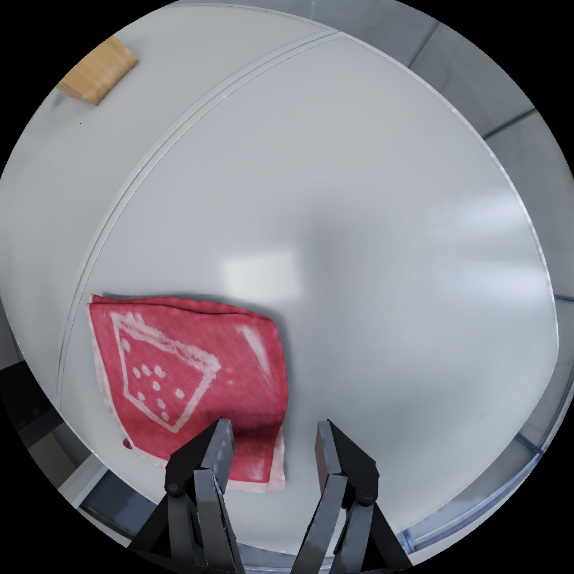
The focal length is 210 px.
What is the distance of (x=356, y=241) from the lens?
116 mm

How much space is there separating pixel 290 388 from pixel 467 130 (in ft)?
0.881

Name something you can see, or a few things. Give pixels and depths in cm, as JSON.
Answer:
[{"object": "red cloth", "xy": [178, 362], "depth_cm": 10.3}]

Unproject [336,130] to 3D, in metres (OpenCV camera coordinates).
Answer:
(0.032, -0.102, 0.109)

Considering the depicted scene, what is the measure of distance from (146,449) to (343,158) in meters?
0.274

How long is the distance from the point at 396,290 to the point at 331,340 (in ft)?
0.166

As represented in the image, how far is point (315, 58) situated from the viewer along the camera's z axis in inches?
3.99

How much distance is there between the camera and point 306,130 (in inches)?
4.31

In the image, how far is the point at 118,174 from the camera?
11.1 cm

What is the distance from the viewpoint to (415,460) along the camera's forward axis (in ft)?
0.433

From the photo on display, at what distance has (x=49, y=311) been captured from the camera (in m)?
0.122

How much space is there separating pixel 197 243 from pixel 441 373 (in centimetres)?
19.6

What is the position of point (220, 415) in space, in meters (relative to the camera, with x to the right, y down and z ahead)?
(-0.041, 0.080, 0.110)

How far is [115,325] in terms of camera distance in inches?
3.87

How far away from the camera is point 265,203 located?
0.375ft
